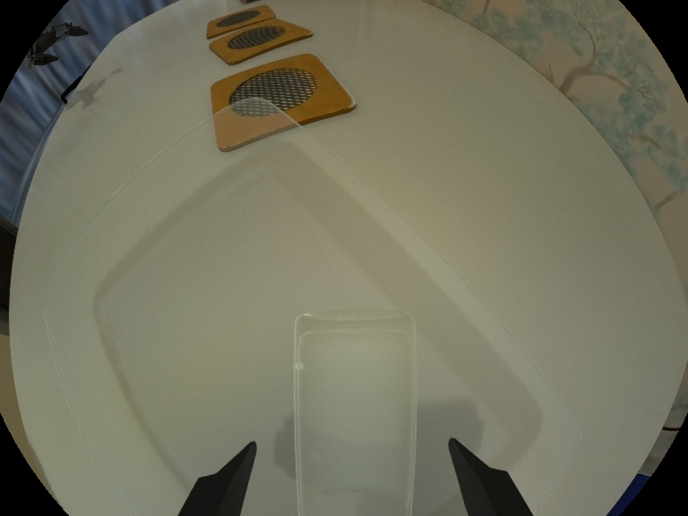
Q: How far is the spot at pixel (309, 117) from the wooden coaster at (264, 40)?
A. 242 mm B. 508 mm C. 1065 mm D. 2234 mm
A: A. 242 mm
Q: Where along the depth axis is the wooden coaster at (264, 40), counting from the camera?
A. 296 mm B. 83 mm C. 157 mm
A: A. 296 mm
Q: Judging from the image, how far is the spot at pixel (244, 38) from the clear glass at (353, 358)?
A. 491 mm B. 73 mm C. 260 mm D. 137 mm
A: A. 491 mm
Q: Check whether the distance from the camera to the clear glass at (353, 358) exceeds 50 mm.
A. Yes B. No
A: A. Yes
Q: Which one's nearer, the spot at pixel (227, 20) or the spot at pixel (309, 117)?
A. the spot at pixel (227, 20) B. the spot at pixel (309, 117)
A: B. the spot at pixel (309, 117)
Q: Next: the spot at pixel (244, 38) or the spot at pixel (350, 108), which is closer to the camera?
A. the spot at pixel (350, 108) B. the spot at pixel (244, 38)
A: A. the spot at pixel (350, 108)
